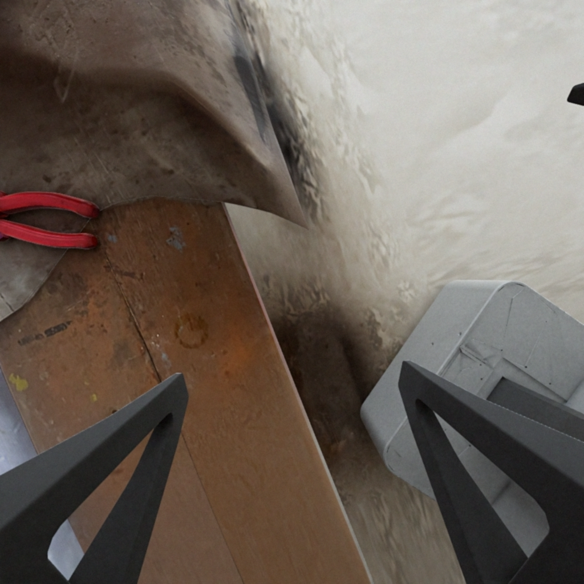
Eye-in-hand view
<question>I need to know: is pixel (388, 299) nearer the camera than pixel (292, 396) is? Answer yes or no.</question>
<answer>No.</answer>
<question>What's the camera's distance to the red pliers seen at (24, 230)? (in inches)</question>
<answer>11.8 in.</answer>
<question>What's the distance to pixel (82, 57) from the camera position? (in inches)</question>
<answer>12.2 in.</answer>
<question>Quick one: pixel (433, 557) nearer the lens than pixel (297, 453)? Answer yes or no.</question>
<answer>No.</answer>
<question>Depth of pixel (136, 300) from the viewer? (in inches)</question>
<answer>12.9 in.</answer>
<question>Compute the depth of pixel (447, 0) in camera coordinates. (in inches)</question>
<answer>30.1 in.</answer>
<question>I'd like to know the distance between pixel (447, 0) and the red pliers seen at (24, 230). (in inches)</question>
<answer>46.2 in.</answer>
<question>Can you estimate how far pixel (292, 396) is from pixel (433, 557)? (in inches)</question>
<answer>38.9 in.</answer>
